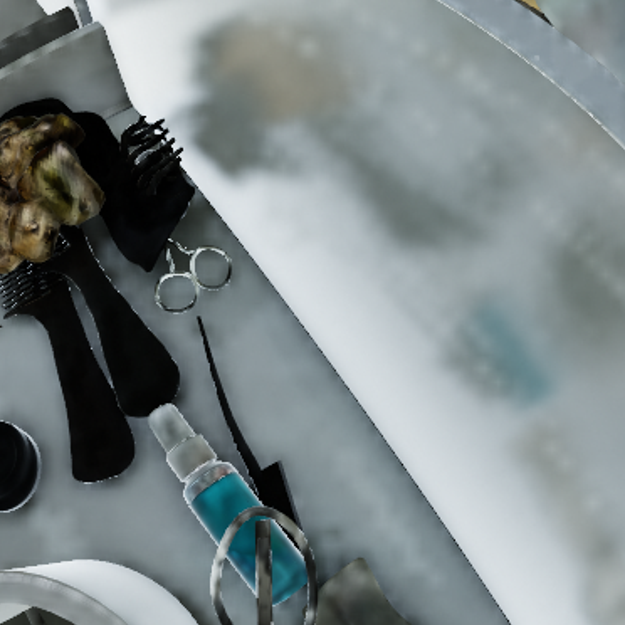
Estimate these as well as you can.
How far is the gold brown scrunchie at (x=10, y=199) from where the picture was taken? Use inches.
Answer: Somewhere near 8.9 inches.
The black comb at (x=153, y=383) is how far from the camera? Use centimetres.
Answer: It's roughly 21.5 centimetres from the lens.
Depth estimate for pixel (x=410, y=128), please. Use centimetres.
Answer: Depth: 9.3 centimetres.
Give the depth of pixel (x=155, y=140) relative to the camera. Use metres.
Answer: 0.253 metres.
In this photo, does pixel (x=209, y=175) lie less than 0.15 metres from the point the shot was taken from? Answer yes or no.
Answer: no
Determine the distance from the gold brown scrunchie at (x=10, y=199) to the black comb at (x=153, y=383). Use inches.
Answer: Close to 5.6 inches.
